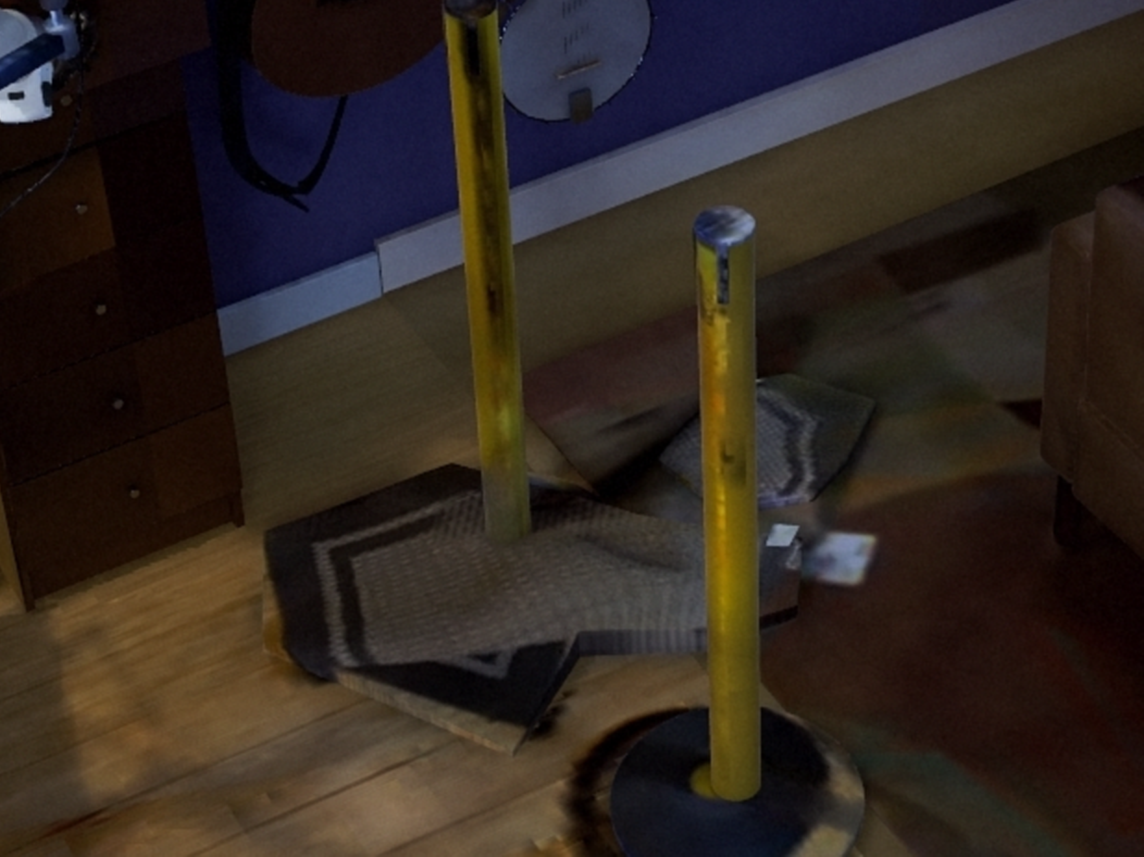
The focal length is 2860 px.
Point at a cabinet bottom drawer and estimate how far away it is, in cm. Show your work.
Location: (56, 528)
Edge pixels: (15, 529), (236, 446)
Size in pixels = sqrt((236 - 15)^2 + (529 - 446)^2) = 236 px
Real size ≈ 35.7 cm
Distance from the camera = focal length * real size / size in pixels = 2860 * 35.7 / 236 = 432.6 cm
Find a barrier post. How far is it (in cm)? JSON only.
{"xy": [698, 789], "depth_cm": 391.4}
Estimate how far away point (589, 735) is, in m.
4.07
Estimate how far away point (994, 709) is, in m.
4.04
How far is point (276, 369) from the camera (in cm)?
471.9
